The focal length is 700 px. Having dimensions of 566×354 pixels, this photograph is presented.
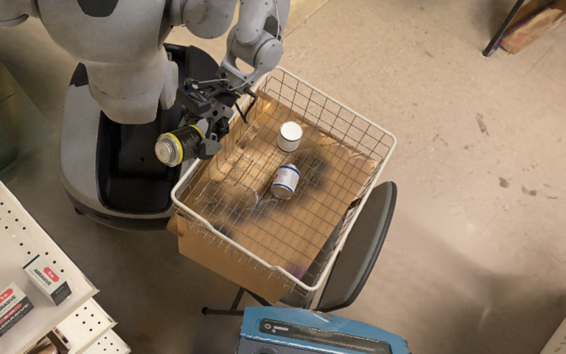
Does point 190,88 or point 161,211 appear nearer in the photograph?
point 190,88

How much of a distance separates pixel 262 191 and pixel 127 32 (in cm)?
65.6

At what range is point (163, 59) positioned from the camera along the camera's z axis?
196.9cm

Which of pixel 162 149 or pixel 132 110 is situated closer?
pixel 162 149

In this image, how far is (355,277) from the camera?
196.6 cm

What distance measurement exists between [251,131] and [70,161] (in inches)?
29.11

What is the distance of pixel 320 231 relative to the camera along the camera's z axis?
202.9 cm

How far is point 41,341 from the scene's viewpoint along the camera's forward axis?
1677 mm

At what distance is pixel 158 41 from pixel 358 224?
2.809 feet

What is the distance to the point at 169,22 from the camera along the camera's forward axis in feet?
5.455

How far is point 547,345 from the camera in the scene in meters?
2.708

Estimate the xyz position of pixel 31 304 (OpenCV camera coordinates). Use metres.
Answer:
(-0.506, 0.257, 1.412)

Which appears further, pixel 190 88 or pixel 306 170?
pixel 306 170

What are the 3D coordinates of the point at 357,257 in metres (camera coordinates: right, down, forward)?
(0.214, 0.233, 2.030)

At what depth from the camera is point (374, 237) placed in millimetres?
2003

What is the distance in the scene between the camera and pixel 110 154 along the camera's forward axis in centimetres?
265.0

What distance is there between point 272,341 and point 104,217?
3.288ft
